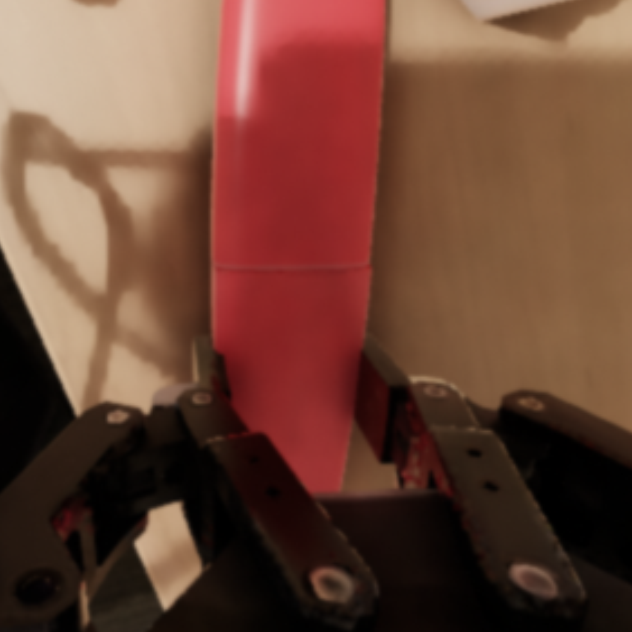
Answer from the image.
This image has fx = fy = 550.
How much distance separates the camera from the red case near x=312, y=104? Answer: I'd estimate 13.0cm.
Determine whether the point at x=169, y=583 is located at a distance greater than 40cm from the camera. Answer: no
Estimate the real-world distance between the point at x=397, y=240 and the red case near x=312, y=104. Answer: My estimate is 5.7cm.
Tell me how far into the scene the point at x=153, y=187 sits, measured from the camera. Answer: 15.0cm.
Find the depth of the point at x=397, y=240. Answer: It's 17.5cm away.
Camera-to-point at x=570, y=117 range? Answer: It's roughly 17.4cm from the lens.
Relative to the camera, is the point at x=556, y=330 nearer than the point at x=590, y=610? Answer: no
